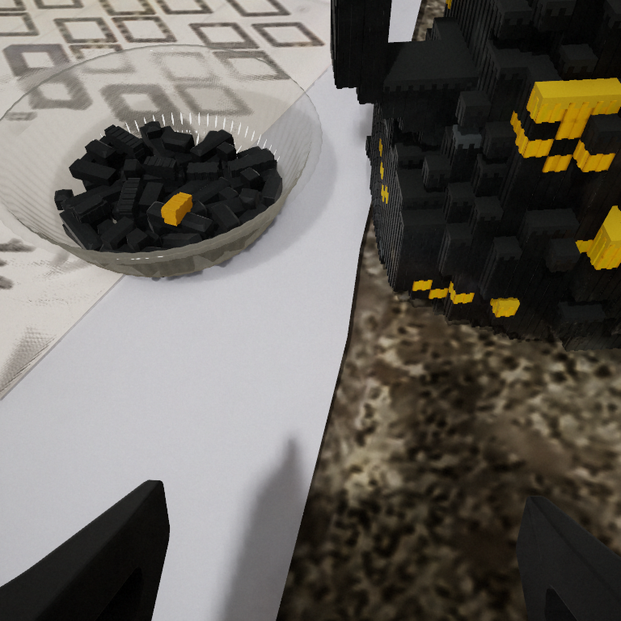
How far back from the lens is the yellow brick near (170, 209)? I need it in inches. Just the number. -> 9.4
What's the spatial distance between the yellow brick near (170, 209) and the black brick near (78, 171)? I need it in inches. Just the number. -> 2.6
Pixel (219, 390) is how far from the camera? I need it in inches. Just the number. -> 8.9
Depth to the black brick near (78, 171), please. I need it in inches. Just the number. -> 10.6
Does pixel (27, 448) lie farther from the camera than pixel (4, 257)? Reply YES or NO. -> NO
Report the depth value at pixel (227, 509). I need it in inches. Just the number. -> 7.8
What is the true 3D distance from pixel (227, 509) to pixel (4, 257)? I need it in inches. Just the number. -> 6.5
